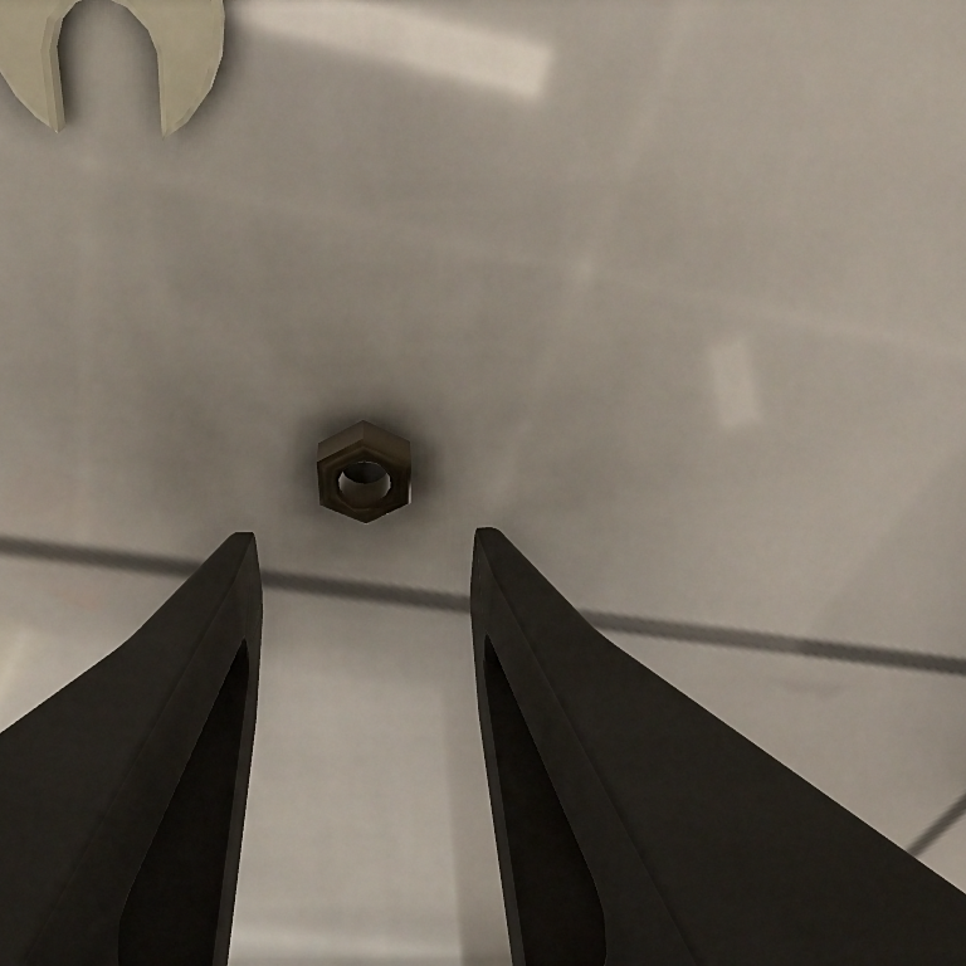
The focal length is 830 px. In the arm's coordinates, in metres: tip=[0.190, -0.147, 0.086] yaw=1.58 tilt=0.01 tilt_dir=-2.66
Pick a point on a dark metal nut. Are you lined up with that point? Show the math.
Dark metal nut: pixel (365, 499)
Where the gripper would land: (366, 517)
Error right in the picture ≈ 0.000 m
Error up in the picture ≈ 0.007 m
Picture right, in the arm's axes = (cos(yaw), sin(yaw)) = (cos(1.58), sin(1.58)) = (-0.009, 1.000)
Picture up, in the arm's axes = (-sin(yaw), cos(yaw)) = (-1.000, -0.009)
Move = error right · picture right + error up · picture up = 0.000 · (-0.009, 1.000) + 0.007 · (-1.000, -0.009) = (-0.007, 0.000) m
Goal = tip + move = (0.190, -0.147) + (-0.007, 0.000) = (0.183, -0.147) m
Distance to move = √((-0.007)² + 0.000²) = 0.007 m
Lined up (within 0.02 m)? 0.007 < 0.02, so yes
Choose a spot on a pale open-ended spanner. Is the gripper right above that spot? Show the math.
Pale open-ended spanner: pixel (179, 54)
Where the gripper would land: (366, 517)
Error right in the picture ≈ -0.017 m
Error up in the picture ≈ 0.064 m
Picture right, in the arm's axes = (cos(yaw), sin(yaw)) = (cos(1.58), sin(1.58)) = (-0.009, 1.000)
Picture up, in the arm's axes = (-sin(yaw), cos(yaw)) = (-1.000, -0.009)
Move = error right · picture right + error up · picture up = -0.017 · (-0.009, 1.000) + 0.064 · (-1.000, -0.009) = (-0.064, -0.018) m
Goal = tip + move = (0.190, -0.147) + (-0.064, -0.018) = (0.126, -0.165) m
Distance to move = √((-0.064)² + (-0.018)²) = 0.066 m
Lined up (within 0.02 m)? 0.066 ≥ 0.02, so no
